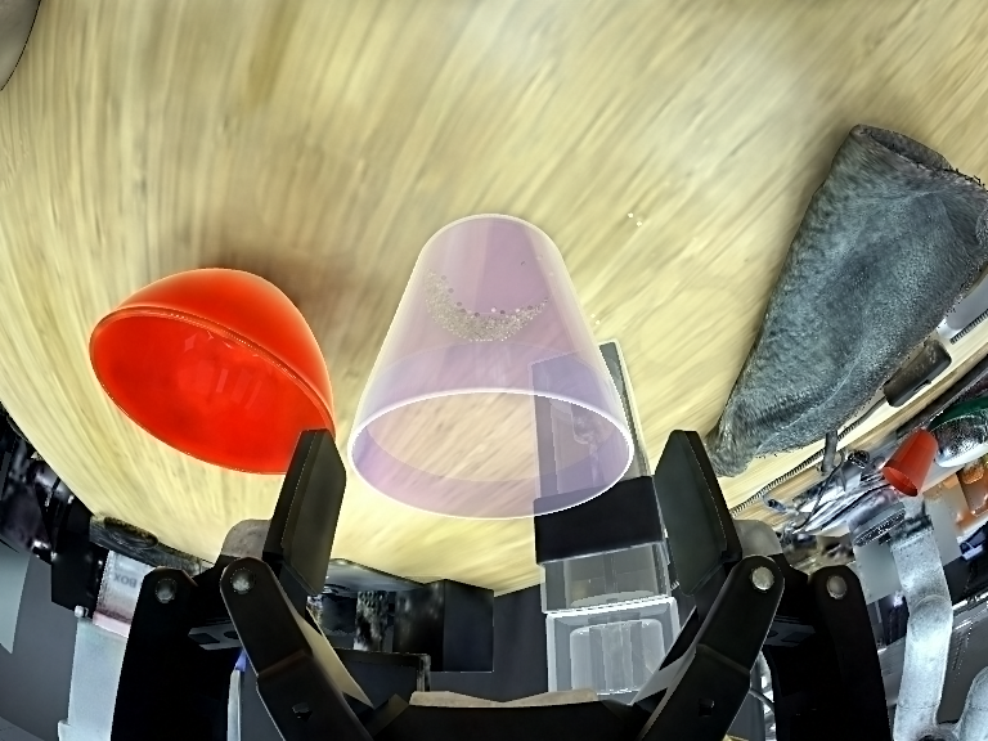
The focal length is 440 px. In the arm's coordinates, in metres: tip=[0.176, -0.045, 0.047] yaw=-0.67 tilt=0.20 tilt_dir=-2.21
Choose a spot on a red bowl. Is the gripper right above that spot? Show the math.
Red bowl: at (236, 336)
Where the gripper would land: (497, 268)
Offset right in the picture ≈ -0.077 m
Offset up in the picture ≈ 0.020 m (measured in the arm's xy plane; from this camera angle, the point appears below the landing spot)
Picture right, in the arm's axes = (cos(yaw), sin(yaw)) = (cos(-0.67), sin(-0.67)) = (0.784, -0.621)
Picture up, in the arm's axes = (-sin(yaw), cos(yaw)) = (0.621, 0.784)
Move = offset right × picture right + offset up × picture up = -0.077 × (0.784, -0.621) + 0.020 × (0.621, 0.784) = (-0.048, 0.063) m
Target = tip + move = (0.176, -0.045) + (-0.048, 0.063) = (0.128, 0.018) m
Length of the move = √((-0.048)² + 0.063²) = 0.079 m
Lined up (within 0.02 m)? 0.079 ≥ 0.02, so no
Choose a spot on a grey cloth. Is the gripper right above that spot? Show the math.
Grey cloth: at (890, 229)
Where the gripper would land: (497, 268)
Offset right in the picture ≈ 0.157 m
Offset up in the picture ≈ 0.044 m
Picture right, in the arm's axes = (cos(yaw), sin(yaw)) = (cos(-0.67), sin(-0.67)) = (0.784, -0.621)
Picture up, in the arm's axes = (-sin(yaw), cos(yaw)) = (0.621, 0.784)
Move = offset right × picture right + offset up × picture up = 0.157 × (0.784, -0.621) + 0.044 × (0.621, 0.784) = (0.150, -0.063) m
Target = tip + move = (0.176, -0.045) + (0.150, -0.063) = (0.326, -0.108) m
Length of the move = √(0.150² + (-0.063)²) = 0.163 m
Lined up (within 0.02 m)? 0.163 ≥ 0.02, so no
